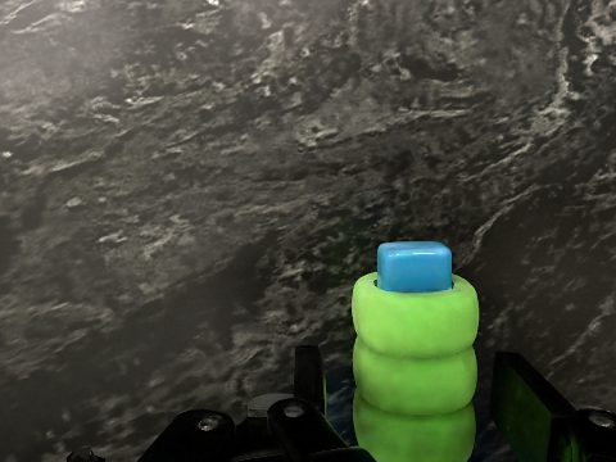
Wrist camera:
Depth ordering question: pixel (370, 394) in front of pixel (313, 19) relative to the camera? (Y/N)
Y
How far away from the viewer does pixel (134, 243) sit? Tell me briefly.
In camera coordinates, pixel (134, 243) has a depth of 18.8 cm.
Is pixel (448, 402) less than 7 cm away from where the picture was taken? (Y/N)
N
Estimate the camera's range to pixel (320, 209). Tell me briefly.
From the lens, pixel (320, 209) is about 18.8 cm away.
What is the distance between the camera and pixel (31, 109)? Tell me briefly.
From the lens, pixel (31, 109) is about 17.8 cm away.
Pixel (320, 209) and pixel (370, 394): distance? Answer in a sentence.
The actual distance between pixel (320, 209) and pixel (370, 394) is close to 6.8 cm.
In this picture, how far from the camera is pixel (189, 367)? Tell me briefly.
The photo places pixel (189, 367) at a depth of 19.8 cm.
